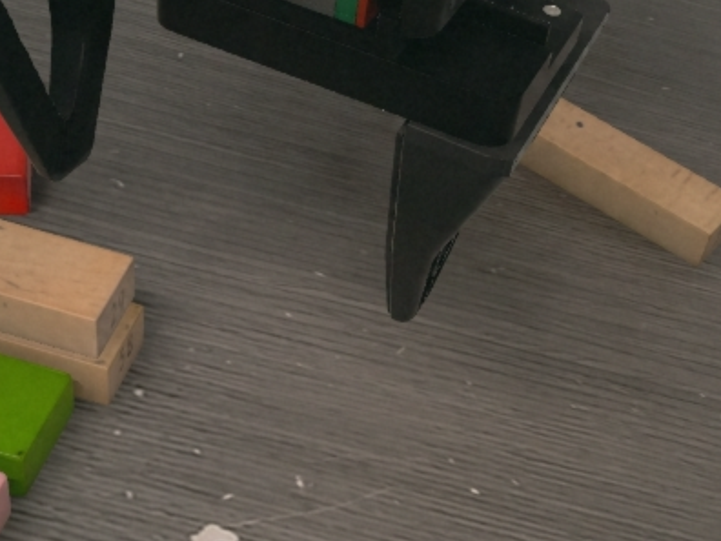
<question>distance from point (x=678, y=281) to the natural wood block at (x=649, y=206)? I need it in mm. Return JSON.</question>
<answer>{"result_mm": 26}</answer>
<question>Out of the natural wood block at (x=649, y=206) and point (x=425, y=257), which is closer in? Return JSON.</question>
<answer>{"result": "point (x=425, y=257)"}</answer>
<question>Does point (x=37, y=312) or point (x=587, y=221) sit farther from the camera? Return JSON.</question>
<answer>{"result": "point (x=587, y=221)"}</answer>
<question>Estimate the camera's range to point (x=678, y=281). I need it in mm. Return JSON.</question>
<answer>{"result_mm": 404}</answer>
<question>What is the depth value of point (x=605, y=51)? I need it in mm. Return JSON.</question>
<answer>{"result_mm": 494}</answer>
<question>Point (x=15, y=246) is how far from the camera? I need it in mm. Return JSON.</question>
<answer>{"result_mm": 336}</answer>
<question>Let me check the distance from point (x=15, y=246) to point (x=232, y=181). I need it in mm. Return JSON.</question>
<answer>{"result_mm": 91}</answer>
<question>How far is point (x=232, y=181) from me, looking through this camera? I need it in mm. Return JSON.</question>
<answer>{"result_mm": 411}</answer>
